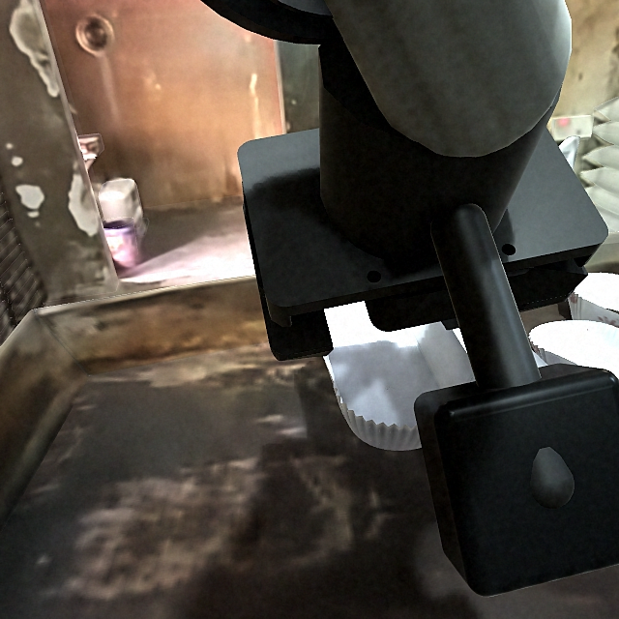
Q1. Which one's further back, point x=365, y=227 or point x=391, y=536?
A1. Point x=391, y=536.

Q2. Who's farther from the camera here, point x=517, y=156 or point x=364, y=281?
A2. Point x=364, y=281.

Q3. Relative to the camera, is point x=284, y=196 nearer than point x=565, y=350? (Y/N)
A3. Y.

Q4. Quick one: depth of point x=298, y=571?
A4. 24.7 cm.

Q5. Report the point-to-point distance between point x=365, y=227 and point x=364, y=281.
A5. 1.5 cm.

Q6. How far apart, point to point, are point x=284, y=196 and point x=391, y=536?
A6. 18.4 cm.

Q7. Estimate the true distance between point x=565, y=350 and point x=298, y=571.
A7. 24.7 cm.

